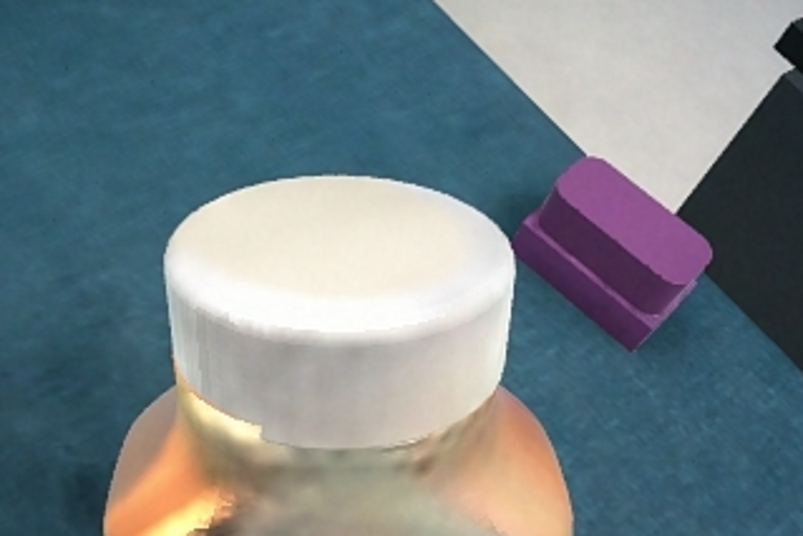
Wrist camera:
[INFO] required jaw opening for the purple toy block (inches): 2.3
